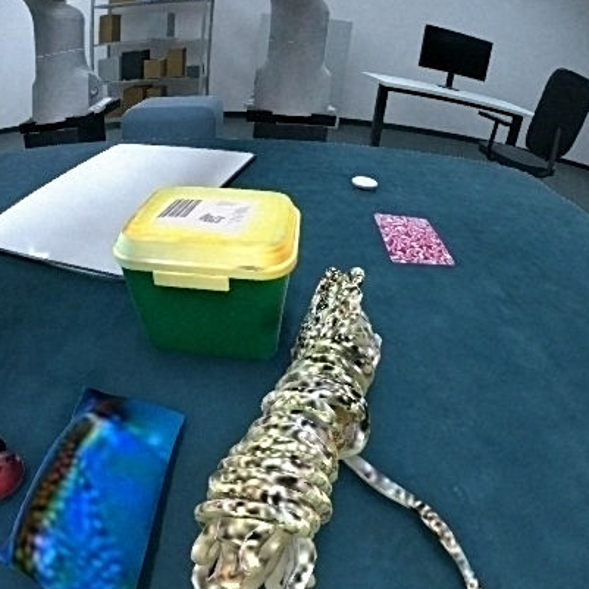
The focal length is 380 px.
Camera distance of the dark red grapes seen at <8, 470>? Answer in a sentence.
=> The dark red grapes seen at <8, 470> sits 11.8cm from the camera.
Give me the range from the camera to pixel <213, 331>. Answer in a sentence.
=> Pixel <213, 331> appears at a camera distance of 18.3cm.
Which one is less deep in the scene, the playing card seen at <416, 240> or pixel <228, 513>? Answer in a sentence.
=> Of the playing card seen at <416, 240> and pixel <228, 513>, the lower depth value goes to pixel <228, 513>.
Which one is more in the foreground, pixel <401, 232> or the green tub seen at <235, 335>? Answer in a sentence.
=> Comparing pixel <401, 232> and the green tub seen at <235, 335>, the smaller distance from the camera belongs to the green tub seen at <235, 335>.
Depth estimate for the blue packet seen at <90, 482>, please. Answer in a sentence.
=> The distance from the camera to the blue packet seen at <90, 482> is 11.2cm.
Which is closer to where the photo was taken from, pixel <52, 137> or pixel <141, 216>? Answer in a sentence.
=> Of the two, pixel <52, 137> and pixel <141, 216>, the one nearest the camera is pixel <141, 216>.
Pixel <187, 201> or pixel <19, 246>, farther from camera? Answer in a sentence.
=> When pixel <187, 201> and pixel <19, 246> are compared by camera distance, the farther is pixel <19, 246>.
